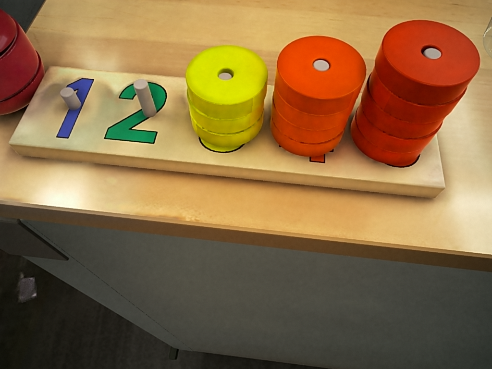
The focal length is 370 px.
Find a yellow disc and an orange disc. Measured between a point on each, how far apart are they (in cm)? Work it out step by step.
Yellow disc: at (221, 58), depth: about 16.9 cm
Orange disc: at (301, 96), depth: about 14.6 cm
Gap in the image plane: about 4.1 cm
Depth gap = 16.9 - 14.6 = 2.3 cm
Distance = sqrt(gap in the image plane^2 + depth gap^2) = sqrt(4.1^2 + 2.3^2) = 4.7 cm
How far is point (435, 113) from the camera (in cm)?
14.5
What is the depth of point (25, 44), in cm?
18.9
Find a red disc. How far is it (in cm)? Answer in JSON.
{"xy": [439, 110], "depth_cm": 14.4}
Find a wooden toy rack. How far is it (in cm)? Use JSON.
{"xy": [125, 110], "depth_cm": 19.4}
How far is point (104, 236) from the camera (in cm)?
20.4
